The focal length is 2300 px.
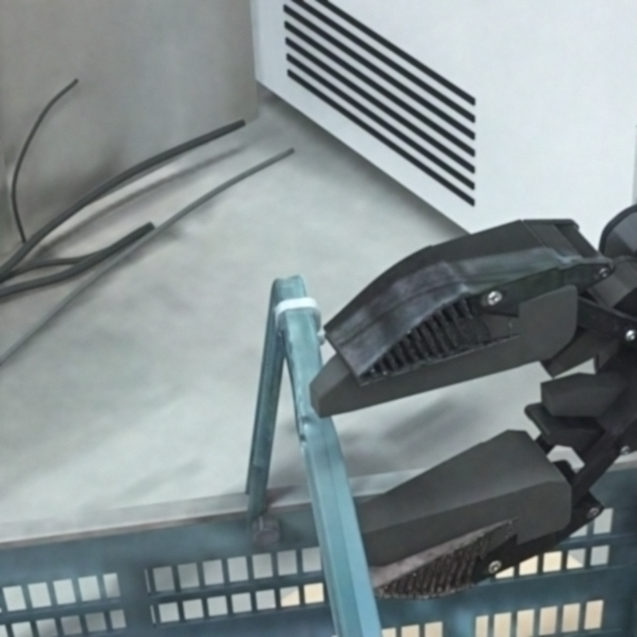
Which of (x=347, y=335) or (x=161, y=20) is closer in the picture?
(x=347, y=335)

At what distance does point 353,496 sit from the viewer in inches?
34.38

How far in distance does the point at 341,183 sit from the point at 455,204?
0.443 feet

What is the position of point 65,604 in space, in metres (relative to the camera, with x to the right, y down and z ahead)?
(-0.098, 0.111, 0.890)

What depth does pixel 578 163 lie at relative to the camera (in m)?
1.630

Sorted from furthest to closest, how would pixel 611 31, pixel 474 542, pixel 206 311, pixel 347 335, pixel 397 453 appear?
pixel 206 311, pixel 397 453, pixel 611 31, pixel 474 542, pixel 347 335

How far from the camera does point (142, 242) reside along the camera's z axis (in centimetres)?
183.5

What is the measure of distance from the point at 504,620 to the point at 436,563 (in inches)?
8.98

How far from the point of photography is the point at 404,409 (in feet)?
5.540

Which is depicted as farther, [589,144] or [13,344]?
[13,344]

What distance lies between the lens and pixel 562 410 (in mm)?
766

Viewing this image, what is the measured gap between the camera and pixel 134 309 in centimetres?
178.2

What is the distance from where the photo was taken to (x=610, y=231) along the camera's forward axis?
2.493ft

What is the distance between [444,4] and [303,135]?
29.4 centimetres

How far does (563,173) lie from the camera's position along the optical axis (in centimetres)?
165.1

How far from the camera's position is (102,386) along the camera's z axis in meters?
1.719

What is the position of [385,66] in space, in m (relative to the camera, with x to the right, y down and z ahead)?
(0.052, -0.195, 1.775)

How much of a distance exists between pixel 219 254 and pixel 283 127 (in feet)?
0.560

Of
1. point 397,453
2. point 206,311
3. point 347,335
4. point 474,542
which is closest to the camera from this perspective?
point 347,335

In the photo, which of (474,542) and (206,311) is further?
(206,311)

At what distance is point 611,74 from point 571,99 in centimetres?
5.5

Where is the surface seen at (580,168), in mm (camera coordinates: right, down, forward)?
(186, -106, 1631)

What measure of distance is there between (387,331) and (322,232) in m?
1.150
